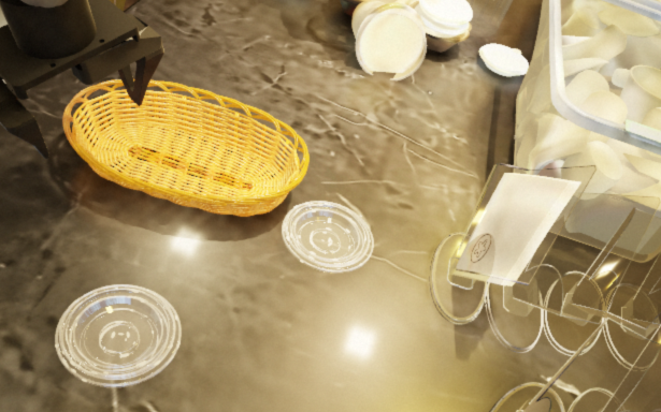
How far is the white lid at column 498, row 61 from me, looking through this camera (inches)? Digits only.
Answer:
37.4
Pixel column 546, row 161 or the clear holders at column 634, row 386, which one's closer?
Answer:
clear holders at column 634, row 386
How far is the clear holder at column 573, row 256 to the clear round disc at column 105, row 321 (inches)? Digits only.
Answer:
16.3
Where along the depth axis is the orange woven basket at column 268, row 195, counting from the camera (inches)? Digits only.
Answer:
23.1
What is the depth separation between pixel column 108, row 397 and pixel column 348, row 328, the farther of the two (inches)? Digits only.
Answer:
3.7
Estimate the distance from the camera to the clear holder at column 573, row 256. Answer in inches. Digits only.
Answer:
23.1
How far is the clear round disc at column 105, row 321 from where the picture was taken (inches)? Digits only.
Answer:
20.1
